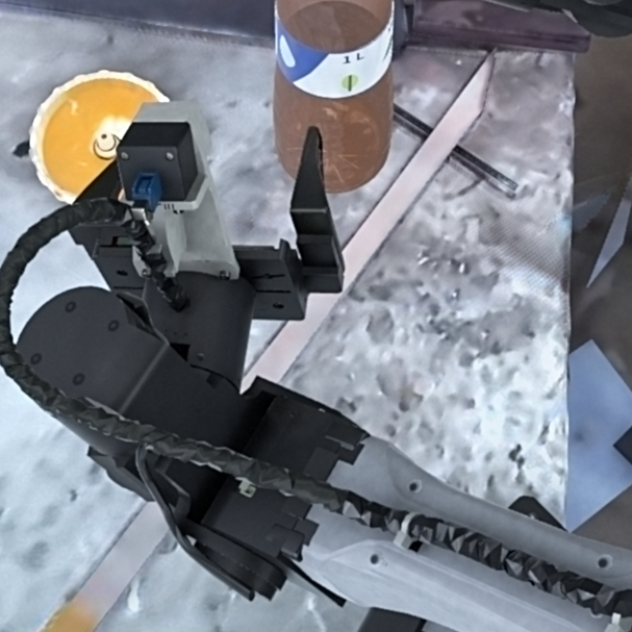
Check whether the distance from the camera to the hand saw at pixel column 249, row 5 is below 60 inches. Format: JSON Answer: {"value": true}
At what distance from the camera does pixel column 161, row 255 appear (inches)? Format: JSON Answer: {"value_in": 25.3}
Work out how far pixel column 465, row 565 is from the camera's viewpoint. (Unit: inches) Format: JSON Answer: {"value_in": 20.9}
